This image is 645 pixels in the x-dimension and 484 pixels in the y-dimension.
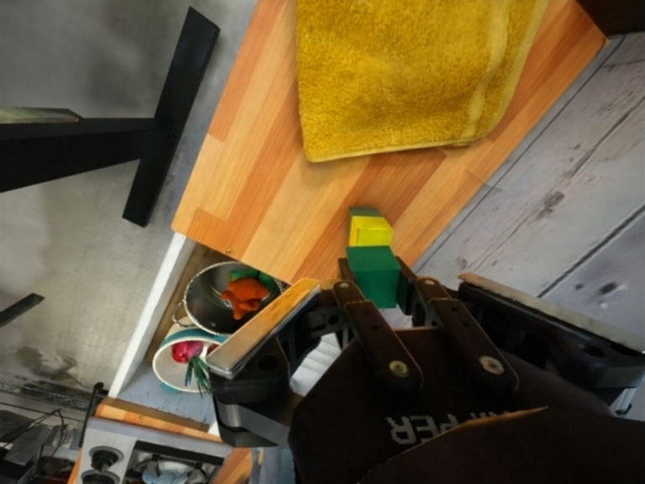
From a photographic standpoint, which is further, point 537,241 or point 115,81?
point 115,81

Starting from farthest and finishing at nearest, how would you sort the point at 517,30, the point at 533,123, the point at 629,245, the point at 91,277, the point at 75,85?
the point at 91,277 > the point at 75,85 > the point at 533,123 > the point at 517,30 > the point at 629,245

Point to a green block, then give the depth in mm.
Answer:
(362,210), 250 mm

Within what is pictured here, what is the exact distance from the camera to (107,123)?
0.495 metres

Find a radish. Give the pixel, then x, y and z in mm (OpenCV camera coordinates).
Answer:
[183, 349], at (-214, 166, 394)

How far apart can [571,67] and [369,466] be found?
12.70 inches

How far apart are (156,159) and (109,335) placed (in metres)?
0.818

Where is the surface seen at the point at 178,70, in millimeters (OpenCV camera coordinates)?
(-358, -427, 636)

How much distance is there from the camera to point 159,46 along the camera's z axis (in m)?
0.655

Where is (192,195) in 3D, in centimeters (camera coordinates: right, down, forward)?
(-12.6, -4.5, 24.8)

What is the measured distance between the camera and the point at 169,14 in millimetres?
629

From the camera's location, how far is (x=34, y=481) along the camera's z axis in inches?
42.11

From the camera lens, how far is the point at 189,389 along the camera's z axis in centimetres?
41.9

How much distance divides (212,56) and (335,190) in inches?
26.45

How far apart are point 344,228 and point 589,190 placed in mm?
185

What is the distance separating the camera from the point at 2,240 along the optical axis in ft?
2.824

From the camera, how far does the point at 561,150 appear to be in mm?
201

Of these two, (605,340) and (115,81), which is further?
(115,81)

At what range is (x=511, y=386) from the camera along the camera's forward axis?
64 millimetres

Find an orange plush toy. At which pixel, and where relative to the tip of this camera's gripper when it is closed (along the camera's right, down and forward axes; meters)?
[243,291], offset (-0.139, 0.050, 0.180)

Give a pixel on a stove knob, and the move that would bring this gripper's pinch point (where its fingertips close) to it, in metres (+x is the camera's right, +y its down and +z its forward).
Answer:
[107,458], offset (-0.362, 0.316, 0.224)
